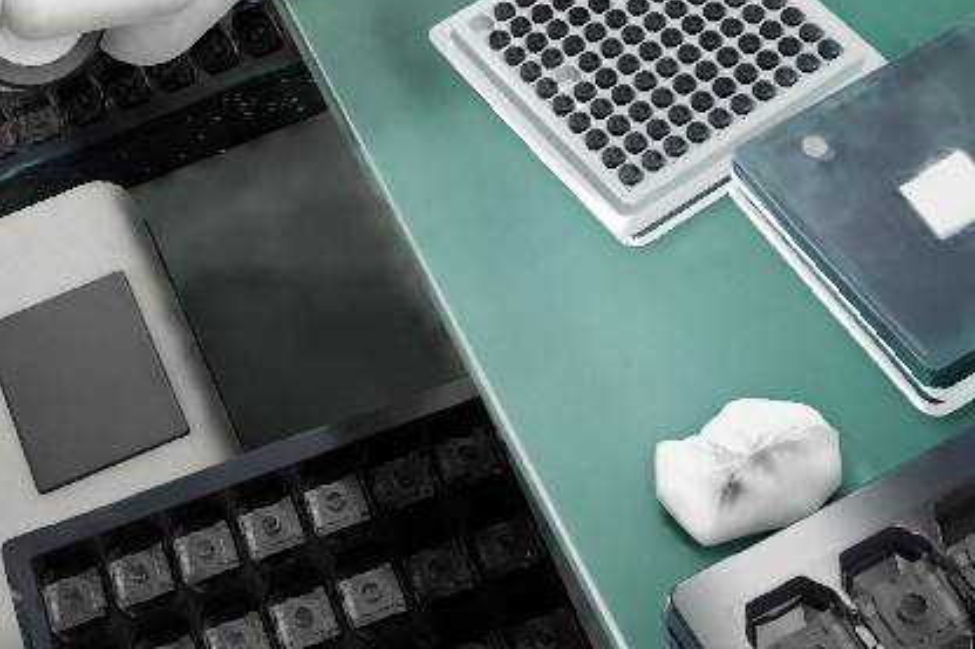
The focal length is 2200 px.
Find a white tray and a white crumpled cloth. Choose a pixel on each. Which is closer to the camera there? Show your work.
White tray: at (469, 29), depth ≈ 149.0 cm
White crumpled cloth: at (800, 460), depth ≈ 125.5 cm
Comparison: 125.5 < 149.0
Closer to the camera: white crumpled cloth
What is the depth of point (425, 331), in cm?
226.7
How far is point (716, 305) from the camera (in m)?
1.362
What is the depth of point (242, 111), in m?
2.425
